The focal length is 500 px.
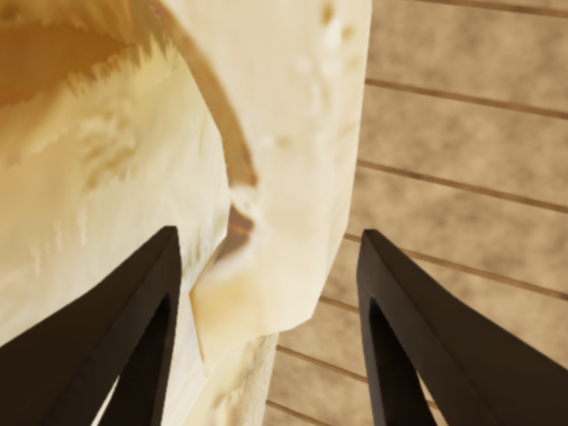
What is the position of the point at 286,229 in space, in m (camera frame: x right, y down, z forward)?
(0.000, 0.004, 0.108)

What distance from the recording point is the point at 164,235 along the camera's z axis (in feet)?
0.335

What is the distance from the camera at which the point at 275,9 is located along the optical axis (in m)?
0.075

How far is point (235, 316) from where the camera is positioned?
0.140 meters

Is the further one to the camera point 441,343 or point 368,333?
point 368,333

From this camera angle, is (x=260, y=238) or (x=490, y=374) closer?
(x=490, y=374)

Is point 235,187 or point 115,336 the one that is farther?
point 235,187

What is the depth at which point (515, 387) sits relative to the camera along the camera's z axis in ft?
0.193

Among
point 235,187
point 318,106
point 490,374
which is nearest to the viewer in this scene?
point 490,374

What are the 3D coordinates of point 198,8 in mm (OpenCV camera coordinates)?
(-14, -33, 79)

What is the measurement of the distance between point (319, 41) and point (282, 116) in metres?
0.016

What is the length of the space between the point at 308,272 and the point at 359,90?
0.042 meters

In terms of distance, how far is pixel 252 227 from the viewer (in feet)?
0.366

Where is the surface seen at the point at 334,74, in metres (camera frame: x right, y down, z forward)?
(0.008, -0.022, 0.079)

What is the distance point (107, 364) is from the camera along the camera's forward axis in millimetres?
67

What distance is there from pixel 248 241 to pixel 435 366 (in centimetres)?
5.6

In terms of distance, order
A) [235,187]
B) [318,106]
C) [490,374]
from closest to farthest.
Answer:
[490,374] < [318,106] < [235,187]

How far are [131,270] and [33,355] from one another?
0.027 meters

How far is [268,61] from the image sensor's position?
8.1 centimetres

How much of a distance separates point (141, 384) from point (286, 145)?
53mm

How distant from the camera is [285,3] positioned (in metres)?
0.074

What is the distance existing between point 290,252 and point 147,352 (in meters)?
0.037

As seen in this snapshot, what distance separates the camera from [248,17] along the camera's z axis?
0.254ft
